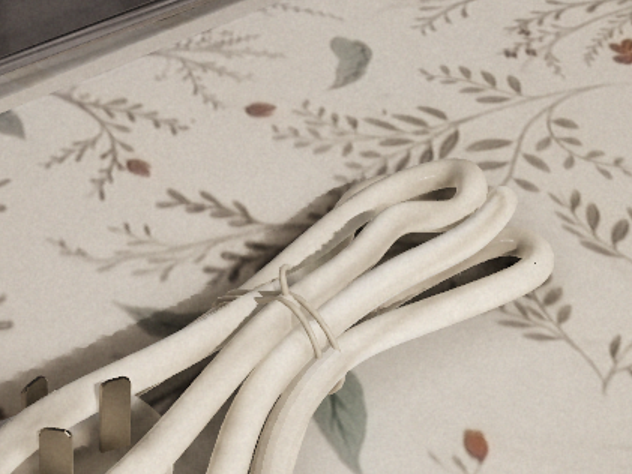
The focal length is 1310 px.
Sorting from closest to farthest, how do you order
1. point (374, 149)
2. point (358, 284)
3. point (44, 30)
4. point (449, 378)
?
point (358, 284)
point (449, 378)
point (374, 149)
point (44, 30)

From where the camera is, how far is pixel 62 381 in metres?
0.297

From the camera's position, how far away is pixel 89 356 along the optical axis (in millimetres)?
304

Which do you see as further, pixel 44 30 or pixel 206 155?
pixel 44 30

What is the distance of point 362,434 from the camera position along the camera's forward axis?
0.977 ft

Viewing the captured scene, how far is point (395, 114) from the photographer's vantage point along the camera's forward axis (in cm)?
38.4

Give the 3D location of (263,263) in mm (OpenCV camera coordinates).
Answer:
(-13, 7, 333)

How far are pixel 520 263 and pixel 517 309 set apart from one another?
15mm

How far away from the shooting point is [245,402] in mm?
264

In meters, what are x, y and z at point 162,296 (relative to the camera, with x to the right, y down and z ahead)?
(-0.038, 0.015, 0.320)

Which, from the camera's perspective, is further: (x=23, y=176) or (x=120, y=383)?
(x=23, y=176)

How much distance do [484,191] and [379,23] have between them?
0.107 m

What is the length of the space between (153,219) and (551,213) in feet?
0.353

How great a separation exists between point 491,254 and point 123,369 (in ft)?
0.380

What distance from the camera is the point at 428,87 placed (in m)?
0.395

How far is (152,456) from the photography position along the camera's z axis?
23.9cm

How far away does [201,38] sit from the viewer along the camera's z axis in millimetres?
400
